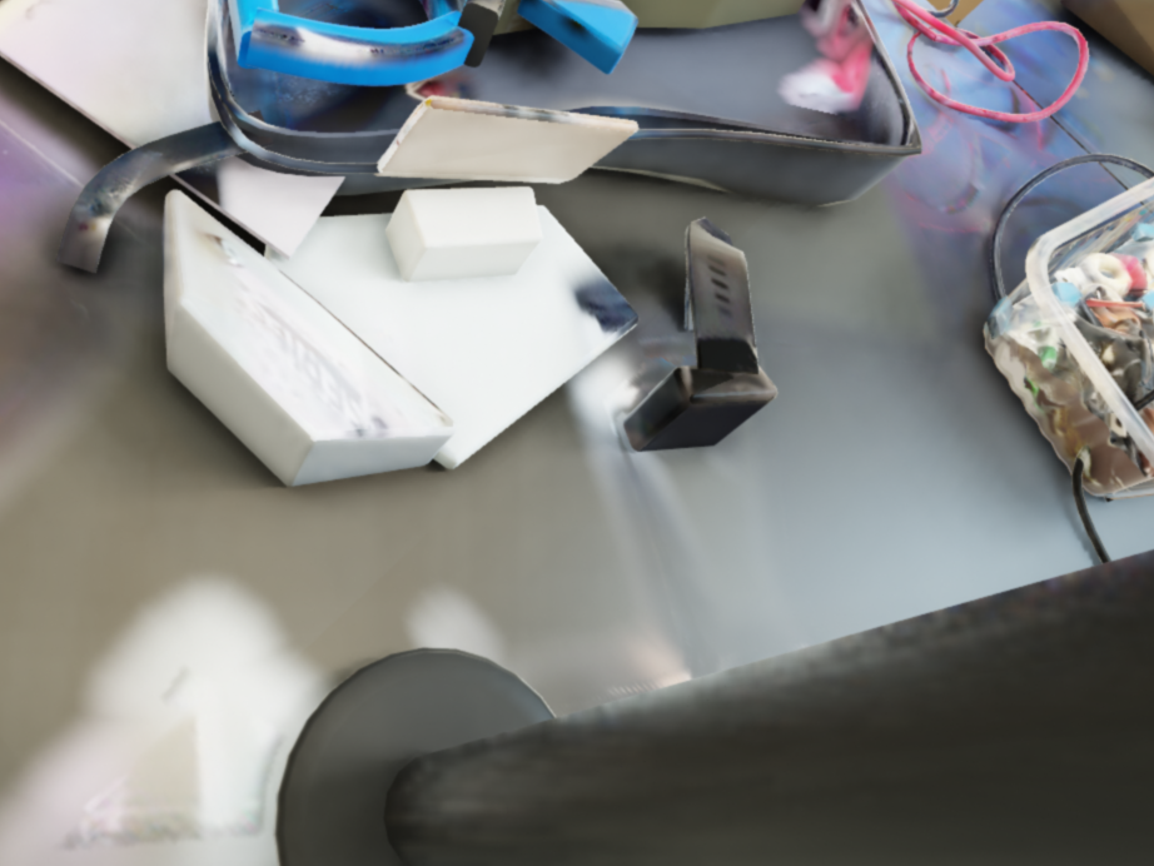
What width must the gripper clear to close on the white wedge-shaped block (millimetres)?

49

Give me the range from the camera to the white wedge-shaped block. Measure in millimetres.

330

